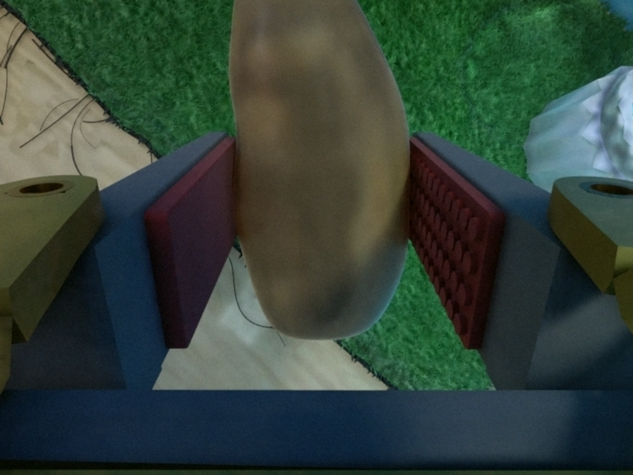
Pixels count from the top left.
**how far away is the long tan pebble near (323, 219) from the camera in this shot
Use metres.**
0.086

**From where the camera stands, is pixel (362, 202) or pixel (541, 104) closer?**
pixel (362, 202)

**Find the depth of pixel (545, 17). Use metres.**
0.313

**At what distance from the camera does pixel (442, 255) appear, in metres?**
0.070

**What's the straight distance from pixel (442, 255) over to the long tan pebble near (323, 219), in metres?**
0.026

